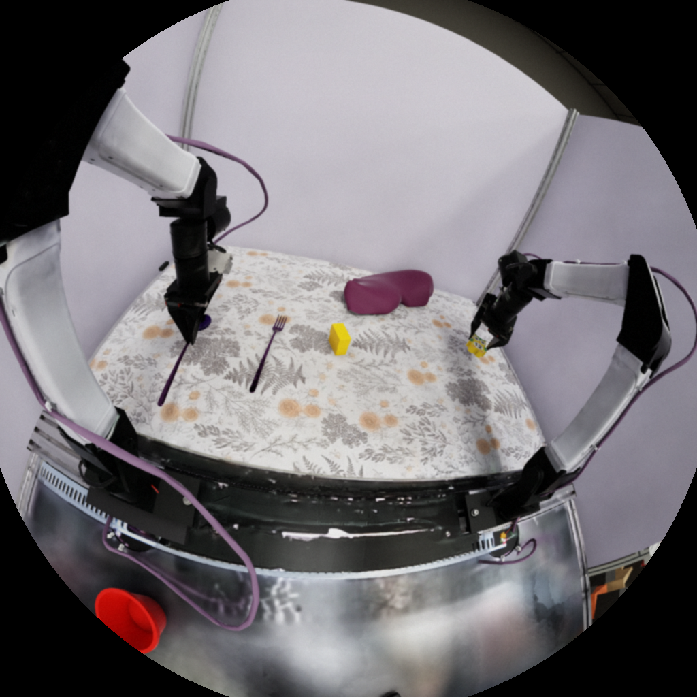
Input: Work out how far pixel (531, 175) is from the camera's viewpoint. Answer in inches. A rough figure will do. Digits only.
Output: 23
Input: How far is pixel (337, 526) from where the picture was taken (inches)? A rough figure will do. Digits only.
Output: 12
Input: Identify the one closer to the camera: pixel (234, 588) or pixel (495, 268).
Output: pixel (234, 588)
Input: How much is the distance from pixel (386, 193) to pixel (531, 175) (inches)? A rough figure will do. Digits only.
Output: 22
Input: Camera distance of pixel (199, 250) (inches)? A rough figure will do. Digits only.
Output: 12
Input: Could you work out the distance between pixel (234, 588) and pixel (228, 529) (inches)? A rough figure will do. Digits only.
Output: 4
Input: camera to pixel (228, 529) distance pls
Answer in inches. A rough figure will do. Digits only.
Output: 10
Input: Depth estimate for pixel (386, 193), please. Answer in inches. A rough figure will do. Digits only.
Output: 27
